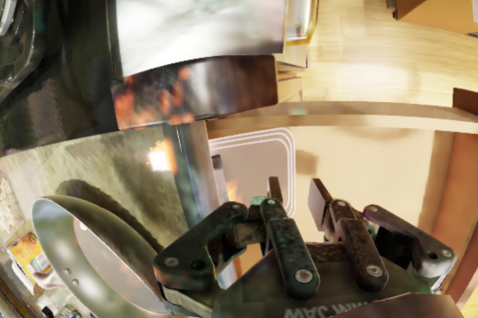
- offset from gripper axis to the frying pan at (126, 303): 7.4 in left, then 6.1 in down.
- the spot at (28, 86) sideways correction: 9.7 in left.
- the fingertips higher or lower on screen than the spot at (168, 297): Higher.
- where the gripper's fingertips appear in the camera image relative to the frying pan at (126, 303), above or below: Above.
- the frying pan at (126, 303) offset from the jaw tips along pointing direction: 0.4 in.
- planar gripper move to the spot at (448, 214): 8.8 in right, then 2.5 in down.
